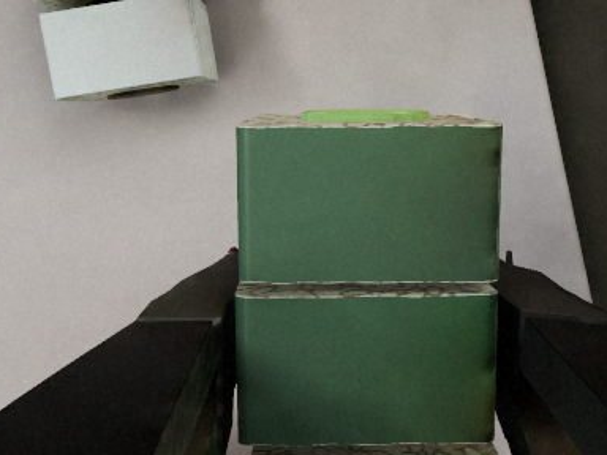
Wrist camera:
**Say the depth of the white block @ <90, 60>. I need it in mm.**
205 mm

**What's the distance from my viewpoint to the green block @ <440, 214>? I need it in mm.**
113 mm

**Looking at this photo, what's the depth of the spot at <342, 125>? I need it in mm.**
112 mm

**is the spot at <508, 402> behind the spot at <229, 217> depth-wise
Return a boolean.**
false

**Please report the distance between the lens and the spot at <566, 417>. I need it in mm.**
108 mm

**What distance is the spot at <120, 150> from the camera at? I need it in mm.**
244 mm

**I need to know which of the spot at <212, 48> and the spot at <440, 438> is farther from the camera.**
the spot at <212, 48>

